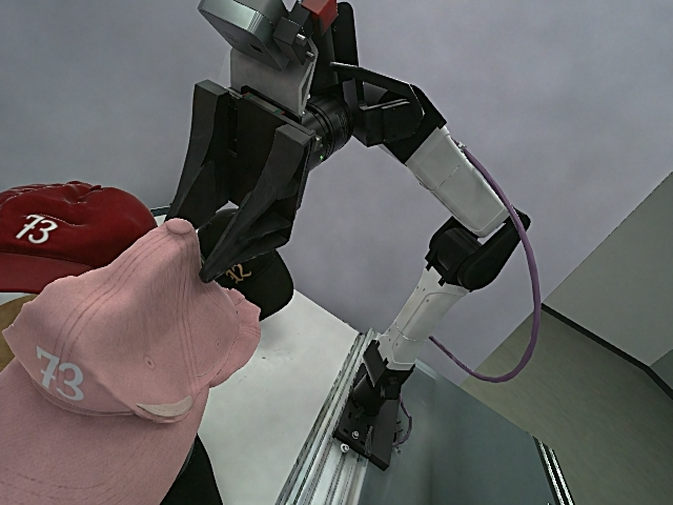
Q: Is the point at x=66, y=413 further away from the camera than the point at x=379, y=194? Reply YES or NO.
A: NO
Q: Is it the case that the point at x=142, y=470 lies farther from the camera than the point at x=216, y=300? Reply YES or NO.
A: NO
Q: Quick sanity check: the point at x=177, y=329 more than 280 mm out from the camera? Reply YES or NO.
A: NO
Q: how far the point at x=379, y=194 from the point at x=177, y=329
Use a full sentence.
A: Measured point to point, the point at x=379, y=194 and the point at x=177, y=329 are 655 mm apart.
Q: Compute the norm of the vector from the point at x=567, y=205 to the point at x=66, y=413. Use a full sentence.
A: Measured point to point, the point at x=567, y=205 and the point at x=66, y=413 are 851 mm apart.
